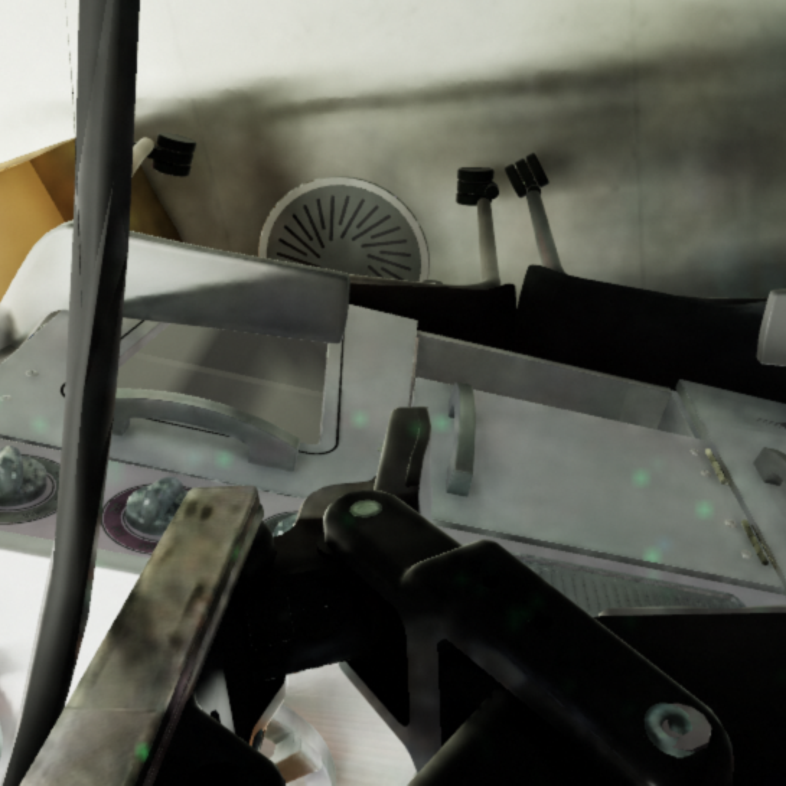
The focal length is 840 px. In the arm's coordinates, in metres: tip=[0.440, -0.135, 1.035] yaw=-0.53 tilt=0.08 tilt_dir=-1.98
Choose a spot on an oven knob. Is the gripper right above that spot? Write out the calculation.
Oven knob: pixel (22, 478)
Where the gripper would land: (481, 38)
Gap right in the image ≈ -0.249 m
Gap up in the image ≈ -0.138 m
Image right, in the arm's axes = (cos(yaw), sin(yaw)) = (cos(-0.53), sin(-0.53)) = (0.863, -0.506)
Image up, in the arm's axes = (-sin(yaw), cos(yaw)) = (0.506, 0.863)
Move = gap right × image right + gap up × image up = -0.249 × (0.863, -0.506) + (-0.138) × (0.506, 0.863) = (-0.285, 0.007) m
Goal = tip + move = (0.440, -0.135) + (-0.285, 0.007) = (0.155, -0.128) m
Distance to move = √((-0.285)² + 0.007²) = 0.285 m
Lined up (within 0.02 m)? 0.285 ≥ 0.02, so no
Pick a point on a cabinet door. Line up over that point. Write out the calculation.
Cabinet door: pixel (628, 501)
Where the gripper would land: (481, 38)
Gap right in the image ≈ 0.077 m
Gap up in the image ≈ -0.236 m
Image right, in the arm's axes = (cos(yaw), sin(yaw)) = (cos(-0.53), sin(-0.53)) = (0.863, -0.506)
Image up, in the arm's axes = (-sin(yaw), cos(yaw)) = (0.506, 0.863)
Move = gap right × image right + gap up × image up = 0.077 × (0.863, -0.506) + (-0.236) × (0.506, 0.863) = (-0.053, -0.243) m
Goal = tip + move = (0.440, -0.135) + (-0.053, -0.243) = (0.387, -0.378) m
Distance to move = √((-0.053)² + (-0.243)²) = 0.249 m
Lined up already (within 0.02 m)? 0.249 ≥ 0.02, so no
